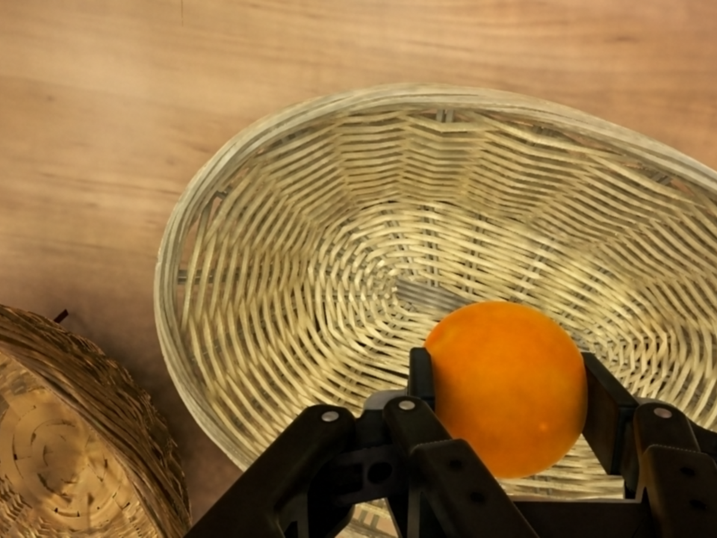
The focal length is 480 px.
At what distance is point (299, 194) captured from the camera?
6.62 inches

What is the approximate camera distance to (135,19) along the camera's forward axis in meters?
0.19

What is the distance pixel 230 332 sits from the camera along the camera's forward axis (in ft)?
0.59

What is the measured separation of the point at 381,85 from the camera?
13.1 centimetres

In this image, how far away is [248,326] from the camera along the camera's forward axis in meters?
0.18

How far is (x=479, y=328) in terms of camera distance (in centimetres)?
14.3

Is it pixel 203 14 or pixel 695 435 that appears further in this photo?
pixel 203 14

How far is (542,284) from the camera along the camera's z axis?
0.19 m

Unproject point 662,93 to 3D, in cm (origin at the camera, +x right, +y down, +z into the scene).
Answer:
(11.4, -6.6, 16.8)

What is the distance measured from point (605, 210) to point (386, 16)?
104 millimetres

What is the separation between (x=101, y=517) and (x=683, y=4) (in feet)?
1.12

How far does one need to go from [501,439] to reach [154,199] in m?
0.16

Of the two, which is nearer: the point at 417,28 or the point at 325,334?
the point at 417,28

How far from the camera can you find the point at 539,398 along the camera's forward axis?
0.426 ft

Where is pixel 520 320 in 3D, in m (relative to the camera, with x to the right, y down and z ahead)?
(0.050, 0.016, 0.143)

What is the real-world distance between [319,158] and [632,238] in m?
0.11

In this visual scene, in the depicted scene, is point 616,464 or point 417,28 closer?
point 616,464
